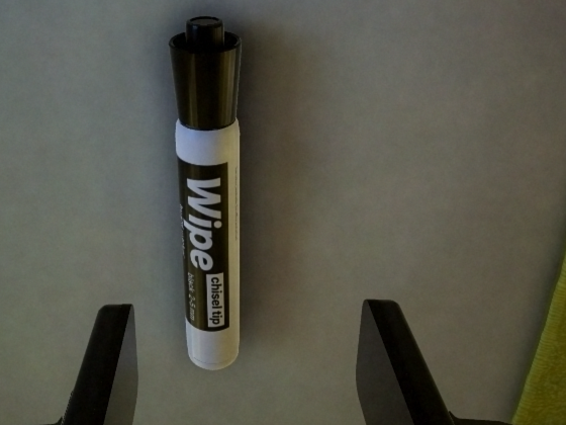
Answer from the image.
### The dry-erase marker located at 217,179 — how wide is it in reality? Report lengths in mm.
18 millimeters

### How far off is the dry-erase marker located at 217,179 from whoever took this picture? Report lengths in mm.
169 millimeters

